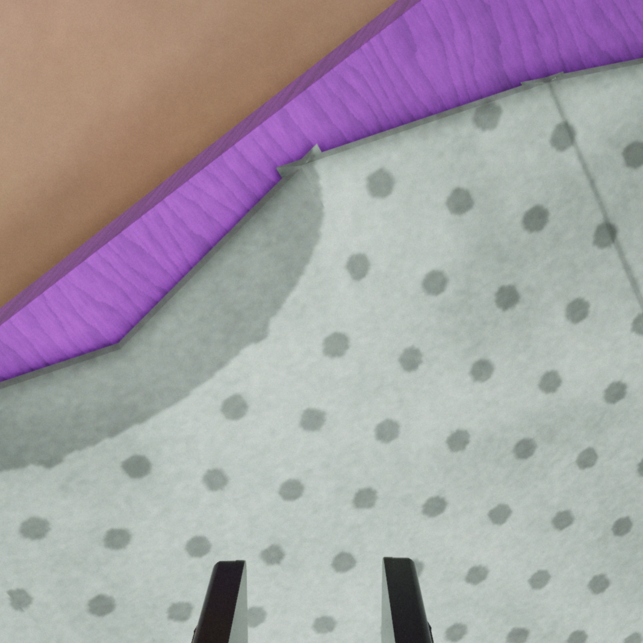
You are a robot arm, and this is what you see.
[request] How much distance separates the camera from point (77,509)? Answer in a sentence.
[reply] The camera is 25.2 centimeters from point (77,509).
[request] How much distance separates the camera from point (184,600)? Answer in a sentence.
[reply] The camera is 27.3 centimeters from point (184,600).
[request] How much distance separates the camera from point (60,630)? Answer in a sentence.
[reply] The camera is 26.7 centimeters from point (60,630).
